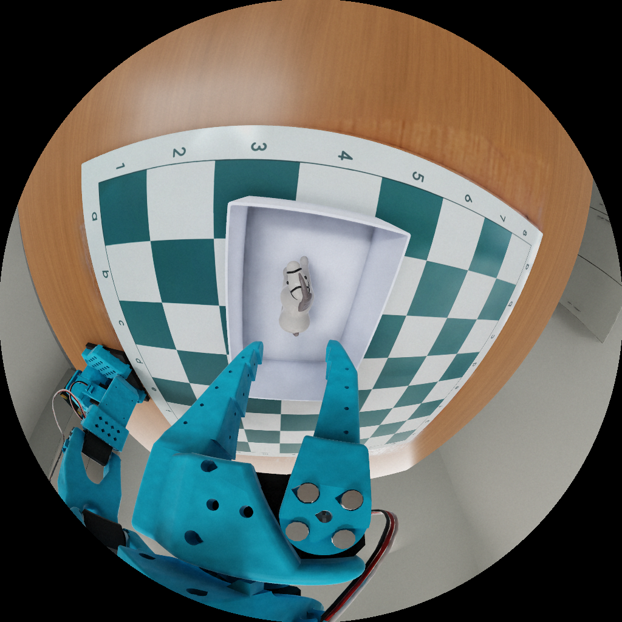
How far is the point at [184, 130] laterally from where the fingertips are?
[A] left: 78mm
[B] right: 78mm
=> A
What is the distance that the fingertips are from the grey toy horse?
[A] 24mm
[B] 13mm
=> A
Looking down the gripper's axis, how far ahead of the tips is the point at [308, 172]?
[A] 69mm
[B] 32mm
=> A
